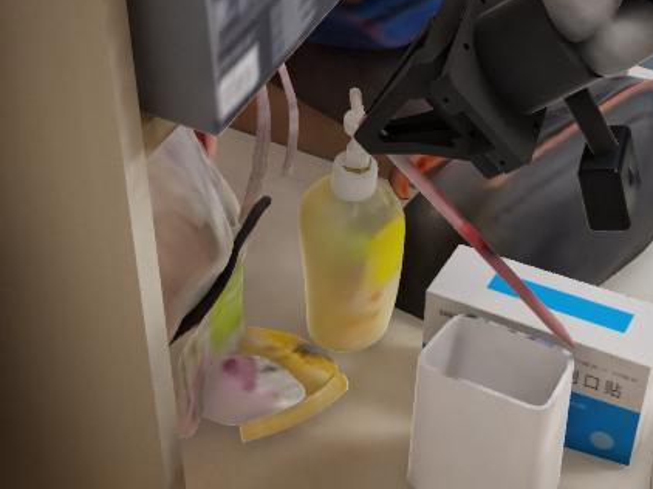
Q: Looking at the picture, what's the actual width of the pale yellow pump bottle at column 369, row 271?
A: About 6.7 centimetres
Q: Depth estimate for the red writing utensil, please.
A: About 97.9 centimetres
